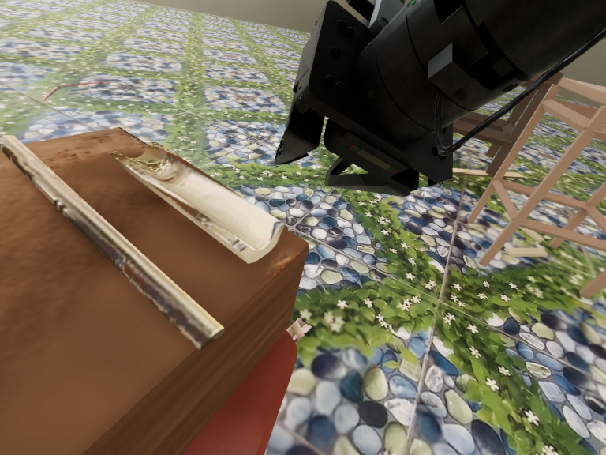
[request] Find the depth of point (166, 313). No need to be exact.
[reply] 0.13 m
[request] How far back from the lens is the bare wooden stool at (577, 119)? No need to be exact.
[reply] 0.59 m
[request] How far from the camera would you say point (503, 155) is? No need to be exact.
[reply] 1.23 m
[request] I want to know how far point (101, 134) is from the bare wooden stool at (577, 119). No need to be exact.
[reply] 0.83 m
